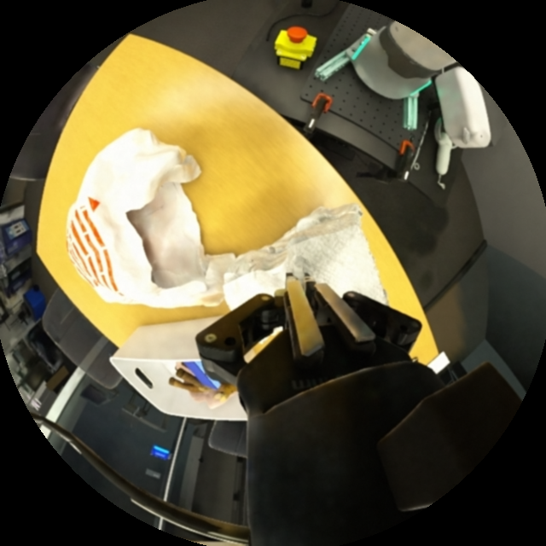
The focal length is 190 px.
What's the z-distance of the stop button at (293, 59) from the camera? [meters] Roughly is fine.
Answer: The stop button at (293, 59) sits about 0.21 m away.
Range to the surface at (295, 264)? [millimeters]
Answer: Depth: 164 mm.
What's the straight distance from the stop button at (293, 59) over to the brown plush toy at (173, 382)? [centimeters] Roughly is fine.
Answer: Around 85 cm.
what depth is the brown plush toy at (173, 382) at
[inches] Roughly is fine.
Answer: The brown plush toy at (173, 382) sits about 18 in away.
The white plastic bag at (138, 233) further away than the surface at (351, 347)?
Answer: Yes.
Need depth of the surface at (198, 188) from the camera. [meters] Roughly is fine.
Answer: 0.34 m.
